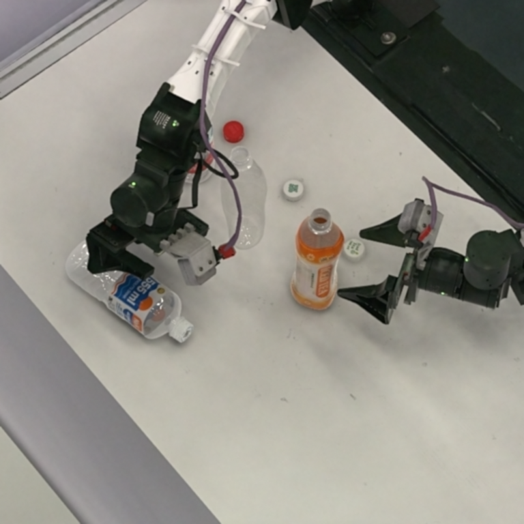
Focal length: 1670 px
### Check whether the red bottle cap at x=232, y=136 measures more than 0.013 m from side to side. (Y/N)
Y

### How far does the camera sit from the red bottle cap at x=232, y=136?
2.46 m

